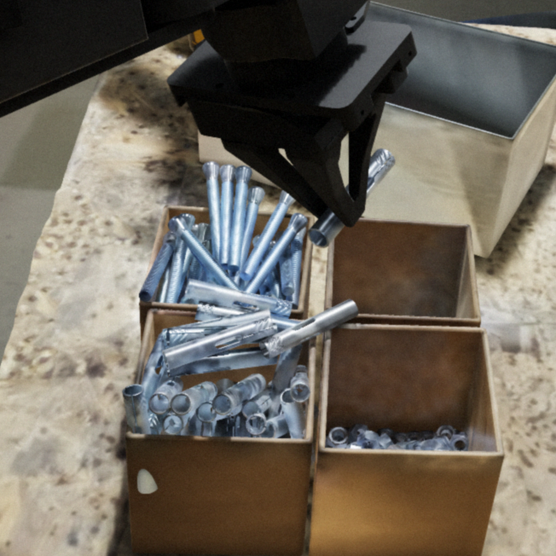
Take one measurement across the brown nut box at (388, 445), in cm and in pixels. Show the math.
Actual size ≈ 11.4 cm
Edge pixels: (315, 443), (503, 449)
Size in pixels = √((503 − 315)² + (449 − 443)²) = 188 px
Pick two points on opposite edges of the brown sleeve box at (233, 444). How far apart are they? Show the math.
Actual size ≈ 10.9 cm
Edge pixels: (125, 442), (311, 446)
Size in pixels = √((311 − 125)² + (446 − 442)²) = 186 px
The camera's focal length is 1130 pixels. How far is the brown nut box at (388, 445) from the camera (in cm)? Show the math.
Depth = focal length × actual size / size in pixels = 1130 × 11.4 / 188 = 68.5 cm
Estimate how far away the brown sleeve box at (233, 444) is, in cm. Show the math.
Depth = focal length × actual size / size in pixels = 1130 × 10.9 / 186 = 66.2 cm
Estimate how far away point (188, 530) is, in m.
0.72
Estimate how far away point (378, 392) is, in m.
0.80
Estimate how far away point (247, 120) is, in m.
0.52
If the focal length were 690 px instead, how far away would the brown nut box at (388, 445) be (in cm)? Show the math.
Depth = focal length × actual size / size in pixels = 690 × 11.4 / 188 = 41.8 cm
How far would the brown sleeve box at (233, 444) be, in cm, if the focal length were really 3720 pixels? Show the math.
Depth = focal length × actual size / size in pixels = 3720 × 10.9 / 186 = 218.0 cm
